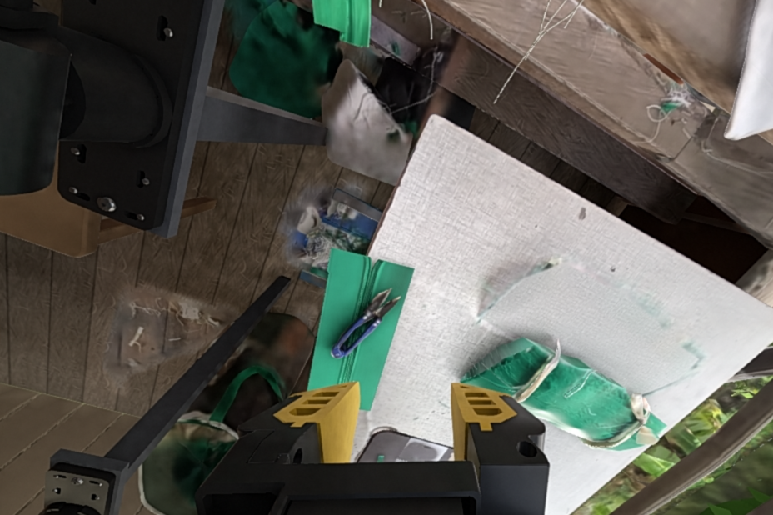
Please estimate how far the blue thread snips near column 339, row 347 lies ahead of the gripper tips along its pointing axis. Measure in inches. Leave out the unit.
6.0
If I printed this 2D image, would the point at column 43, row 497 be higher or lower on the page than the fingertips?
lower
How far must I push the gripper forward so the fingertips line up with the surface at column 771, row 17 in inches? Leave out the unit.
2.0
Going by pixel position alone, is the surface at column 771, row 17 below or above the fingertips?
above
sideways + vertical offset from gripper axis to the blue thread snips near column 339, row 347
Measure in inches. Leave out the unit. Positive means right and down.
[-3.4, 1.9]
